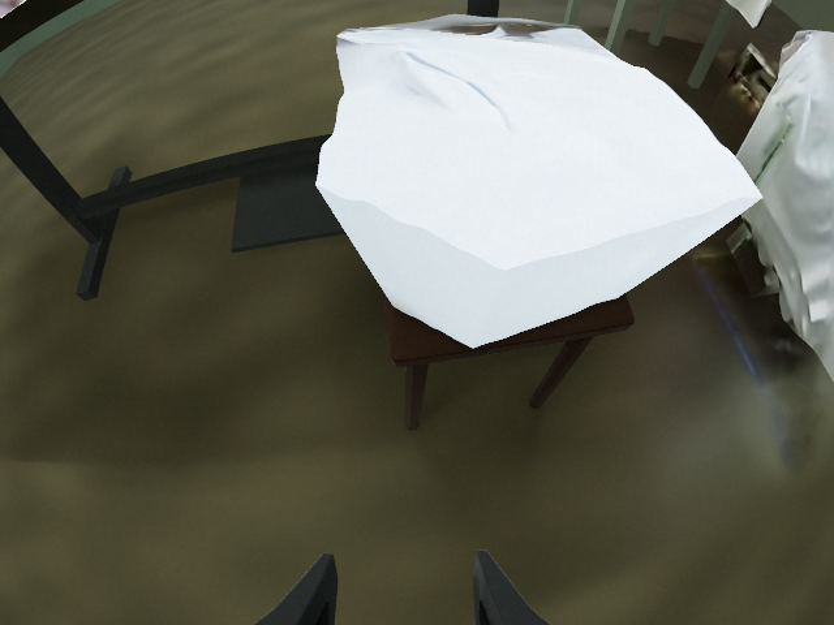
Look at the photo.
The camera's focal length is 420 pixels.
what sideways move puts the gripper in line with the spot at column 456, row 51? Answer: The lateral move that lines the hand up with the spot at column 456, row 51 is 3.6 centimetres to the right.
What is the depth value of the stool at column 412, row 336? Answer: From the look of it, the stool is 39.4 centimetres from the camera.
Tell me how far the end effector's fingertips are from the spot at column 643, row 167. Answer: The straight-line distance between the gripper tips and the spot at column 643, row 167 is 25.1 centimetres.
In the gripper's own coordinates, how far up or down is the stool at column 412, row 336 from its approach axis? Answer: The up/down move of the end effector in its own frame that lines it up with the stool at column 412, row 336 is 3.0 centimetres down.
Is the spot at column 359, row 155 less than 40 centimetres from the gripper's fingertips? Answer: Yes.
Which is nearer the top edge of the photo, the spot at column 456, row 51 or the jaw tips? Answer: The spot at column 456, row 51 is nearer the top of the photo than the jaw tips.
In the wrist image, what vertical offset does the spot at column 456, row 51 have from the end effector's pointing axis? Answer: On the wrist cam picture, the spot at column 456, row 51 is away from where the fingers aim, vertically, by 22.6 centimetres up.
